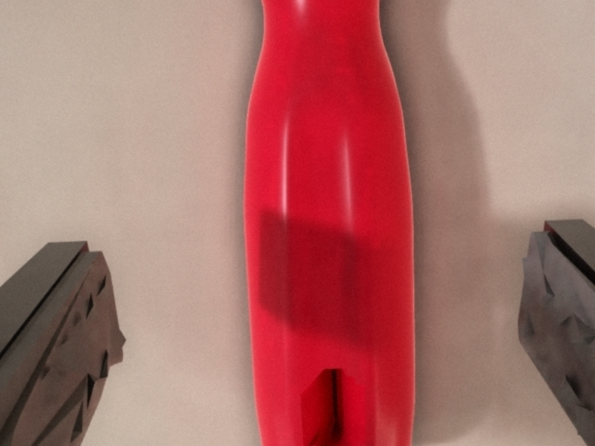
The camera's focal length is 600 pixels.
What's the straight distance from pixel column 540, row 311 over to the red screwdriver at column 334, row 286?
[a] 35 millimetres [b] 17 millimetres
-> [a]
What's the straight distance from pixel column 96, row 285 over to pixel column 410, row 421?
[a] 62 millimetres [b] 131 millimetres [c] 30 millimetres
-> [a]
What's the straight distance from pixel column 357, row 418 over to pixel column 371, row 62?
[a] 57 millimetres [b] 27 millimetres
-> [a]
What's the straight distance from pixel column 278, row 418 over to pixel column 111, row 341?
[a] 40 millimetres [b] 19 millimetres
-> [a]
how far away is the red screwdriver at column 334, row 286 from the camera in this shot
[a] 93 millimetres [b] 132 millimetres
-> [a]
